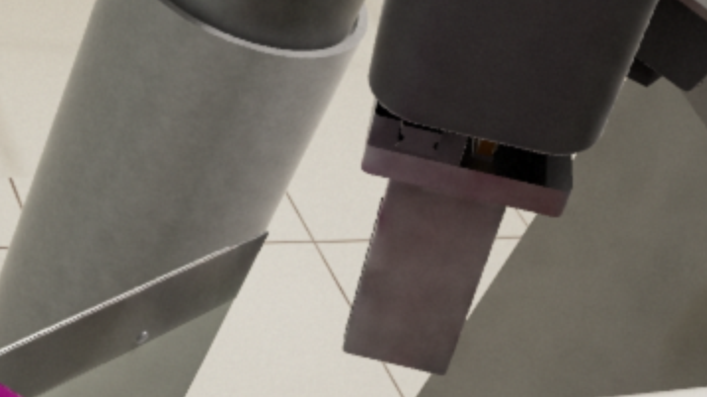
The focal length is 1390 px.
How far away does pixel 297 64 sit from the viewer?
88.9cm

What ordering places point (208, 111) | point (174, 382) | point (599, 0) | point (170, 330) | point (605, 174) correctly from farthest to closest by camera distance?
1. point (605, 174)
2. point (208, 111)
3. point (174, 382)
4. point (170, 330)
5. point (599, 0)

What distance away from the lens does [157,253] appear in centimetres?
97.4

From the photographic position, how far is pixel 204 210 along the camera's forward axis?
954 millimetres

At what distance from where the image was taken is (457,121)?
24.0cm

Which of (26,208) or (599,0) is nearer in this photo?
(599,0)

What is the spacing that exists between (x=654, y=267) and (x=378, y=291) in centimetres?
77.8

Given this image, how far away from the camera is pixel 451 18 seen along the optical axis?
22.8cm

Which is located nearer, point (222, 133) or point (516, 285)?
point (222, 133)

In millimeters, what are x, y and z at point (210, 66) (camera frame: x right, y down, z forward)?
(-91, -84, 878)

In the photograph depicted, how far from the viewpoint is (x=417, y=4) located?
0.229 meters

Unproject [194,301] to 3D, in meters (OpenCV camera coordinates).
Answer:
(-0.073, 0.047, 0.632)

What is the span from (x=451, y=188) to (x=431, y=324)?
5.6cm

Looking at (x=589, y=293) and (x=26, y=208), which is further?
(x=589, y=293)

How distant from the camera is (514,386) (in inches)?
46.39

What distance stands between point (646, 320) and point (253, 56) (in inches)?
14.69

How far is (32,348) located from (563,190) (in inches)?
13.25

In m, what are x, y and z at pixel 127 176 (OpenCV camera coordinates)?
(-0.154, -0.015, 0.939)

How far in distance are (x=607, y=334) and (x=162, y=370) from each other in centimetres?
50.8

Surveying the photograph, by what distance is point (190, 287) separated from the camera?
617mm

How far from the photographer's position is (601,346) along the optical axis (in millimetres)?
1085

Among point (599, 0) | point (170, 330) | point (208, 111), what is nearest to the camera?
point (599, 0)

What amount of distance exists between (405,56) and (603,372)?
87.9cm
